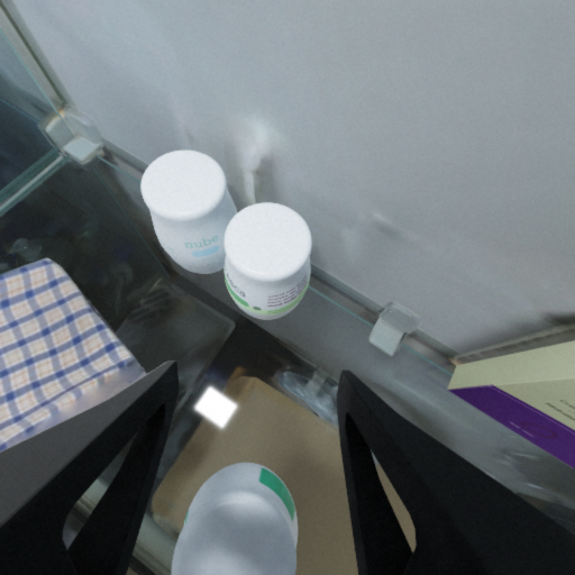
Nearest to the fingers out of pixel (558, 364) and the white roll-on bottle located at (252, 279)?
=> white roll-on bottle located at (252, 279)
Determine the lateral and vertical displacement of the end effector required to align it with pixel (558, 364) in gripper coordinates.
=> 13.3 cm right; 1.4 cm down
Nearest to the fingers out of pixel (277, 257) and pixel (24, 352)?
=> pixel (277, 257)
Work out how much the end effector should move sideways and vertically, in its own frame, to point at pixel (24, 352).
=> 15.9 cm left; 4.9 cm down
